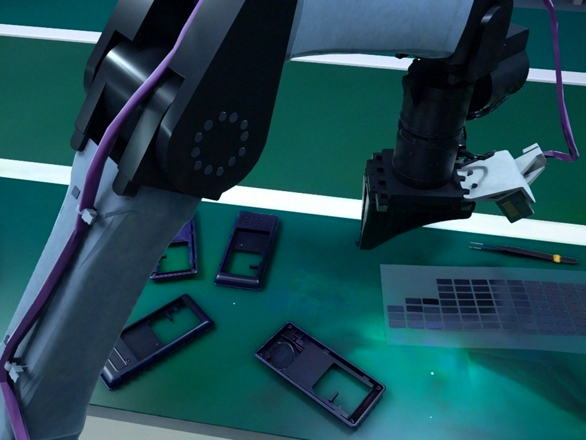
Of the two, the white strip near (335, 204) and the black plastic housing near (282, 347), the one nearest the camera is the black plastic housing.
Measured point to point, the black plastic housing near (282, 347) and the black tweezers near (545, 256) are 34.2 centimetres apart.
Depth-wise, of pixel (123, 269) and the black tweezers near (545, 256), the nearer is pixel (123, 269).
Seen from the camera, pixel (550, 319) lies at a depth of 61.4 centimetres.
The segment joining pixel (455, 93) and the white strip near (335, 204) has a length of 32.2 centimetres.
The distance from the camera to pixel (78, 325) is 32.1 centimetres.
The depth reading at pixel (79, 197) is 31.0 centimetres.
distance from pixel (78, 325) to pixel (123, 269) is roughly 4.1 centimetres
